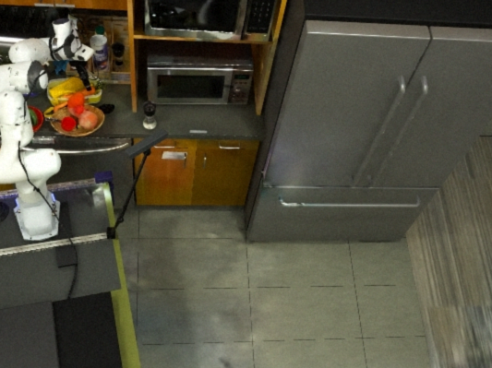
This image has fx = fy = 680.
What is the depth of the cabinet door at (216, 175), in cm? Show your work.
True size ≈ 30.0 cm
Edge pixels: (194, 175), (250, 177)
Size in the image = √((250 - 194)² + (177 - 175)²) = 56 px
Depth = focal length · true size / size in the image = 680 · 30.0 / 56 = 364.3 cm
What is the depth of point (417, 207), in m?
3.581
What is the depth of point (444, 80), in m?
2.611
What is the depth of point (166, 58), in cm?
297.7
